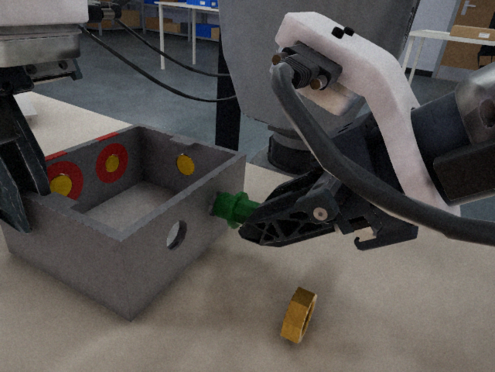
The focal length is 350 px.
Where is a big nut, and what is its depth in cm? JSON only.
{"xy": [295, 315], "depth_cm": 17.9}
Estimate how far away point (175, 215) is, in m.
0.20
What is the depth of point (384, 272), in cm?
24.7
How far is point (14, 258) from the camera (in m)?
0.23
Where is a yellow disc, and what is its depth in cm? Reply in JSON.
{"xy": [183, 161], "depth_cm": 29.3}
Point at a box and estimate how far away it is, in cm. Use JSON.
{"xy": [153, 220], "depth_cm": 18.4}
